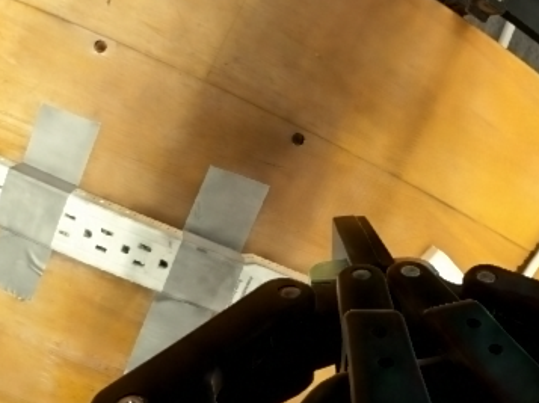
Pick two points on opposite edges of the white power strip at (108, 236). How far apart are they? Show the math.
Physical span ~ 8.3 cm
Edges: (61, 217), (171, 262)
Span in pixels = sqrt((171 - 61)**2 + (262 - 217)**2) = 119 px
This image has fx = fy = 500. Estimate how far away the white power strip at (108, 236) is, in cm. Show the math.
Distance from the camera = focal length * physical span / span in pixels = 500 * 8.3 / 119 = 34.9 cm
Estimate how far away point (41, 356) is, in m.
0.373
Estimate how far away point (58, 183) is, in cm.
33.1
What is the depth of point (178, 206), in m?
0.362
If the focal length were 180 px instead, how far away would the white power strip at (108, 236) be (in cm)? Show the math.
Distance from the camera = focal length * physical span / span in pixels = 180 * 8.3 / 119 = 12.6 cm
